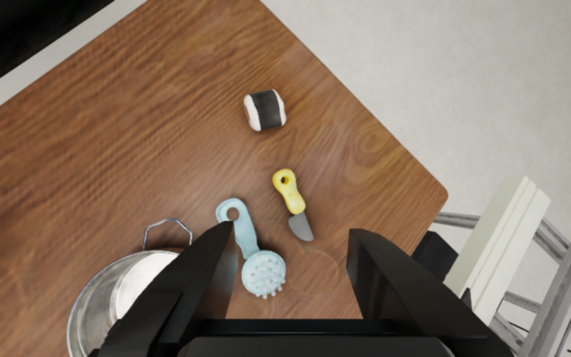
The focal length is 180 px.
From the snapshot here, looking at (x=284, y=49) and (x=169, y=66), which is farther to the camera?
(x=284, y=49)

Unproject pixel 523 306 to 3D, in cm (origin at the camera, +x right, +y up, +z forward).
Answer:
(55.9, -30.1, 42.0)

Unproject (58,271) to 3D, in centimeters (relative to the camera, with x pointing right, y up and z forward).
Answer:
(-19.2, -7.9, 15.2)

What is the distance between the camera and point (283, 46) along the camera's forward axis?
20.4cm

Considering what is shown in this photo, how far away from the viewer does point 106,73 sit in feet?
0.56

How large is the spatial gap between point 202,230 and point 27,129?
171 millimetres

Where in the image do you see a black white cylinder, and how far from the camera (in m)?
(265,113), 0.163 m

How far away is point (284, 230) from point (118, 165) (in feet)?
0.55

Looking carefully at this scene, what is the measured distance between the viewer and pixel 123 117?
0.17m

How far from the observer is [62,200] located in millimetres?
156

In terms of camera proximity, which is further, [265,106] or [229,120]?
[229,120]

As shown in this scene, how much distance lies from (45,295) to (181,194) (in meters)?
0.13

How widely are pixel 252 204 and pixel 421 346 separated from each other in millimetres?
174

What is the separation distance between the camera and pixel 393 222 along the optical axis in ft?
0.70

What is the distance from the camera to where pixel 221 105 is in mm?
187

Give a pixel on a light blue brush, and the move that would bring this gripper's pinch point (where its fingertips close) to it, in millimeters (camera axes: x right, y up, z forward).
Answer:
(254, 274), offset (-32, -56, 77)

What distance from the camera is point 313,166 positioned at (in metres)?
0.20

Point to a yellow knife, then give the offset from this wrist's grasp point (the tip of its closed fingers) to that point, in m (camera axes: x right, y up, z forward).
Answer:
[297,225], offset (0.009, -0.016, 0.096)

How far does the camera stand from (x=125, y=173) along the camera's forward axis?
16.6 centimetres
